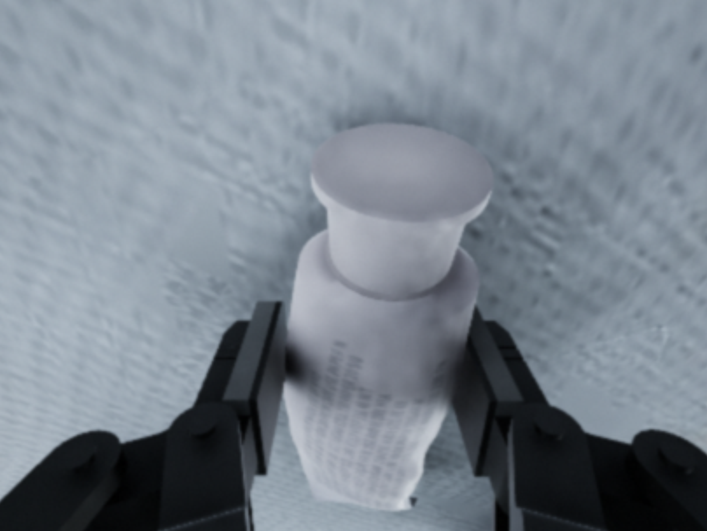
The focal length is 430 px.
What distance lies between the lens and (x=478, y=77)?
89 millimetres

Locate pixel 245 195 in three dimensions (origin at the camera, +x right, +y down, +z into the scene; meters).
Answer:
(-0.027, -0.018, 0.108)

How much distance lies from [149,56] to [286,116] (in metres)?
0.030

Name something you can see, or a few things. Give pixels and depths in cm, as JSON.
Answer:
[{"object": "white tube", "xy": [375, 440], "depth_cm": 11.3}]

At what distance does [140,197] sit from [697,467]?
126mm

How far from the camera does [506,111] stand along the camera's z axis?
0.094 metres

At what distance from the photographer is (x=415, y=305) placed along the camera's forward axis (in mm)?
77

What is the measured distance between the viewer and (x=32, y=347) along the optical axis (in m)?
0.149

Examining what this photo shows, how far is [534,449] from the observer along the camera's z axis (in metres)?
0.073

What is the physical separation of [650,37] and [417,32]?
4.7cm

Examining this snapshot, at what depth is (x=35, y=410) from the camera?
0.579 feet

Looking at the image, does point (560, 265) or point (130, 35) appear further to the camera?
point (560, 265)

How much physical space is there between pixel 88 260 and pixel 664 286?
17.2 cm

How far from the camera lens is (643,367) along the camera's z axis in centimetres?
16.0

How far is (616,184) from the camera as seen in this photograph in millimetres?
107

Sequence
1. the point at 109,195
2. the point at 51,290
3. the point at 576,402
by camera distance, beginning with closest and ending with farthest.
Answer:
the point at 109,195
the point at 51,290
the point at 576,402

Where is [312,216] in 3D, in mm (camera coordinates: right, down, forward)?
(-11, -13, 113)

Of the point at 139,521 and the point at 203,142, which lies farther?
the point at 203,142
